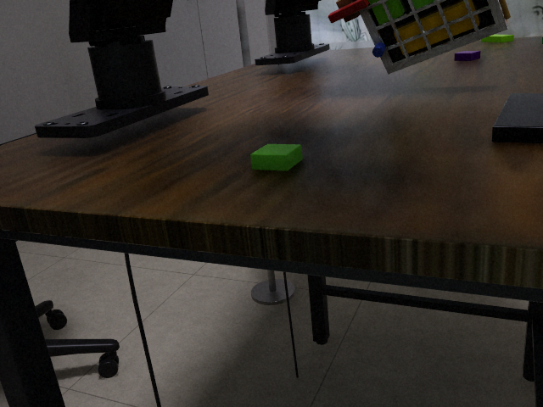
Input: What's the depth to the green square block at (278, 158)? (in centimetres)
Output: 34.6 cm
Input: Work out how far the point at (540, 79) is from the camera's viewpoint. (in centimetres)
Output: 56.9 cm
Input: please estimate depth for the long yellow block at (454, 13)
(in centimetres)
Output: 52.4 cm
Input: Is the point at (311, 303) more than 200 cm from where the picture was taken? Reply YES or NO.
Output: NO
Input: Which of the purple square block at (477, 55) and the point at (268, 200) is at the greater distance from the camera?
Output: The purple square block at (477, 55)
